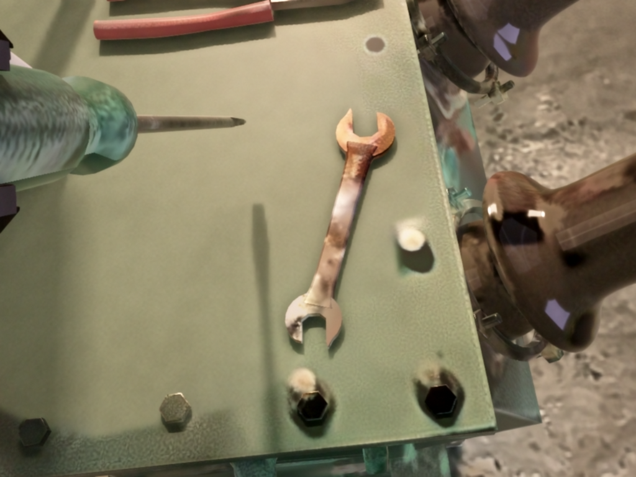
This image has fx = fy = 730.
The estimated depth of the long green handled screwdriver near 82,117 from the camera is 7.5 inches.
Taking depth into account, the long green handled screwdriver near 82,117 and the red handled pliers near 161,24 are 16.3 inches apart.
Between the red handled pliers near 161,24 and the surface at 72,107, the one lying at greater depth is the red handled pliers near 161,24.
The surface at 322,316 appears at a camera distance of 18.1 inches.
